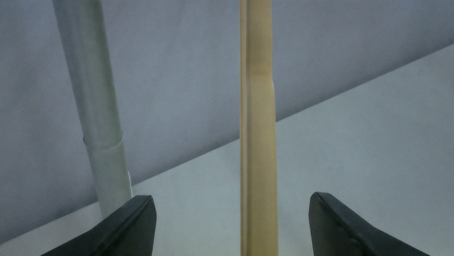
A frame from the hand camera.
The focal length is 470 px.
what is distance of the clothes rack at [115, 183] to the camera
Use cm. Digits only.
29.4
Along the approach direction, how far must the gripper still advance to reach the surface at [45, 185], in cm? Digits only.
23.4
Could you work out how far sideways the hand needs to shift to line up with the clothes rack at [115, 183], in cm? Digits only. Count right as positive.
-7.0
The gripper must shift which way to line up with the surface at [173, 168], left or right?
left
